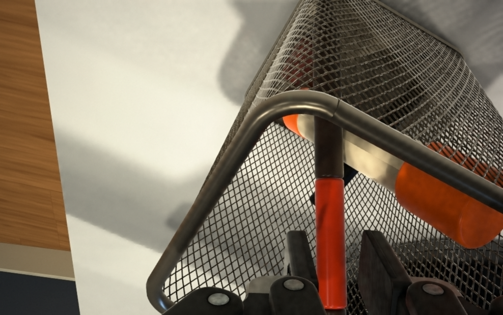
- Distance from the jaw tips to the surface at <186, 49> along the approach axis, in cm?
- ~7 cm
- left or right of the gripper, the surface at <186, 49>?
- left
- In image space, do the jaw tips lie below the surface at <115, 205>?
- yes
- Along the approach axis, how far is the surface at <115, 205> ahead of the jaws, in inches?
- ~5 in
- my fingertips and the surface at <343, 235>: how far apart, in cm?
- ~1 cm
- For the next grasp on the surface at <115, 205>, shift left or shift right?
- left
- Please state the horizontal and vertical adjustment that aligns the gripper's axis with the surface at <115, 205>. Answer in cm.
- 11 cm left, 3 cm down
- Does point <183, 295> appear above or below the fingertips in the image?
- below
